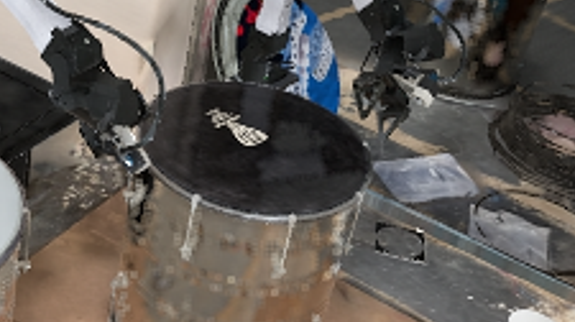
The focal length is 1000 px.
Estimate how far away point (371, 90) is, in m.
1.88
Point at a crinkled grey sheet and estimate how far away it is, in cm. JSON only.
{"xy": [428, 180], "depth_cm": 260.3}
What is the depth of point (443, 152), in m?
2.76
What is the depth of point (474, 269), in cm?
233.6
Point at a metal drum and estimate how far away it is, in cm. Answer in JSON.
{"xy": [221, 182], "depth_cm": 169.1}
